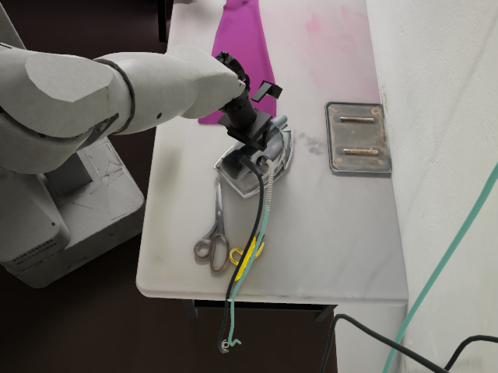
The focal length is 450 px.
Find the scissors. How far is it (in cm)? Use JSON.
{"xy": [208, 237], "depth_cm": 101.3}
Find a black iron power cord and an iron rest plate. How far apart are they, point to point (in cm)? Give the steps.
Black iron power cord: at (251, 165), depth ~ 90.2 cm
Iron rest plate: at (361, 141), depth ~ 115.6 cm
Offset across the image ~ 29.6 cm
Depth offset = 115.6 - 90.2 = 25.4 cm
Straight-line distance = sqrt(offset across the image**2 + depth offset**2) = sqrt(29.6**2 + 25.4**2) = 39.0 cm
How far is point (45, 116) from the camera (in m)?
0.41
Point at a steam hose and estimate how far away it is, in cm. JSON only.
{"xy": [254, 253], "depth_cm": 91.2}
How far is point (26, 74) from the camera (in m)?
0.41
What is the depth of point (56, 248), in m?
1.46
